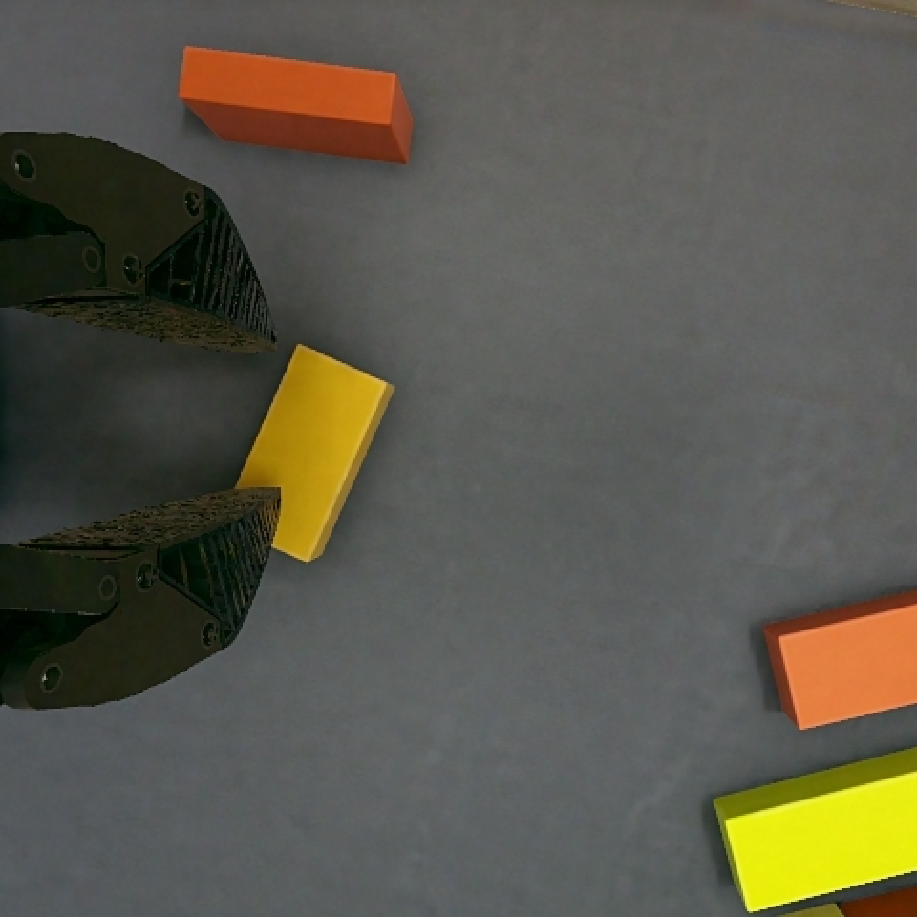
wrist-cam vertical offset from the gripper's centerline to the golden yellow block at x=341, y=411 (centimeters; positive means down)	-0.2
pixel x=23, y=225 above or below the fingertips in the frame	above
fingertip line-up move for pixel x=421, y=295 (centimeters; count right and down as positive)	[+3.5, -3.8]
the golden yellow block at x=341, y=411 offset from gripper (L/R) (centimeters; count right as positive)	+1.5
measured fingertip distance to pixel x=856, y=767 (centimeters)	20.3
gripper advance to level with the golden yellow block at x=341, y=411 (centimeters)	1.6
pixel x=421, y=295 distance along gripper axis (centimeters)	3.4
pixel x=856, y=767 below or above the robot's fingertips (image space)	below
